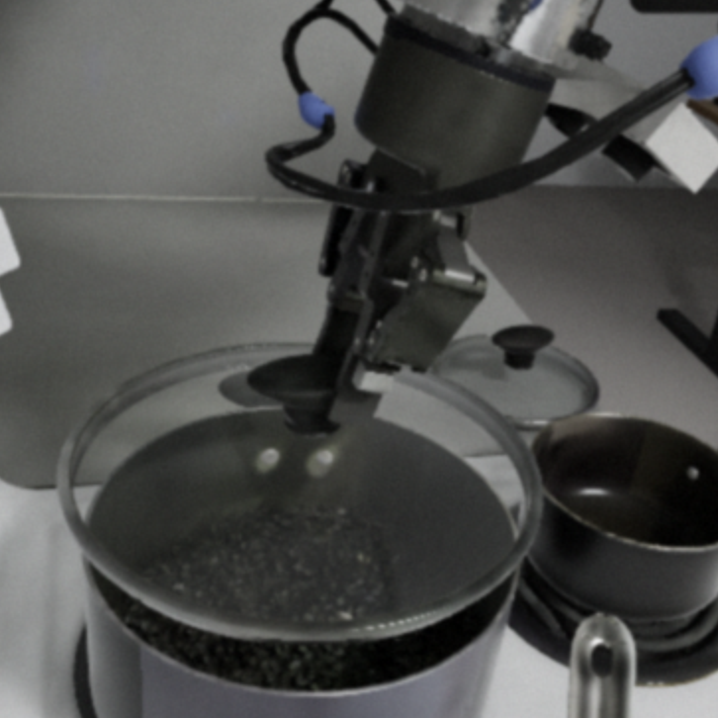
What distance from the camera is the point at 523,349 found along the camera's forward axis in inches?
32.67

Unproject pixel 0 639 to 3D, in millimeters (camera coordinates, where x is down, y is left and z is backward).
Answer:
(158, 201, -564)

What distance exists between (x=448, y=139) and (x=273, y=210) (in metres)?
0.832

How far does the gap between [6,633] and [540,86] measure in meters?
0.427

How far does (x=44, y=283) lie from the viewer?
0.958 meters

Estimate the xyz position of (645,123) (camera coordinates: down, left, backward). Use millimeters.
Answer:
(-94, -115, -376)

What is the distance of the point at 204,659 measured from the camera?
1.795 feet

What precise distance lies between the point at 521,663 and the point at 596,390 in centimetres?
32.7

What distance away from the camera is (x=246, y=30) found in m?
1.103

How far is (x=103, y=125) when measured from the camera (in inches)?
44.17

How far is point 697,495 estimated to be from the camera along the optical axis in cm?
68.3

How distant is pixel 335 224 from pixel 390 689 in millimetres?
215

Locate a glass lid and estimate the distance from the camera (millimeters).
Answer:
(281,517), 410 millimeters

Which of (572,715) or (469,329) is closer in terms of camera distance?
(572,715)

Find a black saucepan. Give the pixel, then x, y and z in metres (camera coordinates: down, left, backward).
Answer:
(689, 515), at (0.115, -0.242, -0.692)

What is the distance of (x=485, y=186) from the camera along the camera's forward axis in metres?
0.311

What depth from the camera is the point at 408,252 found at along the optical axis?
1.293 feet
